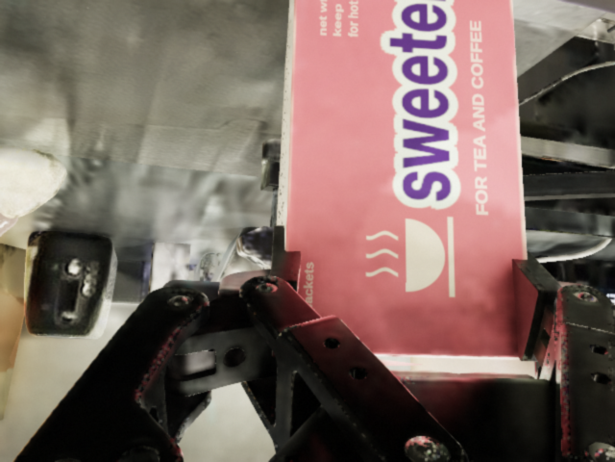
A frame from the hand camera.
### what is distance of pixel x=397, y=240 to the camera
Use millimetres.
Pixel x=397, y=240 sits about 150 mm away.

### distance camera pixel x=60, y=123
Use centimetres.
Close to 51 cm.

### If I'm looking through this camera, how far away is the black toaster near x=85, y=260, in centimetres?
I'd estimate 97 cm.

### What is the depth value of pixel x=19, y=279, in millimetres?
1154 mm.

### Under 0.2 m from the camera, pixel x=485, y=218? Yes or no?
yes

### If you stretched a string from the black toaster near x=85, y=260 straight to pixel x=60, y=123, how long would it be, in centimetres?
Around 52 cm.

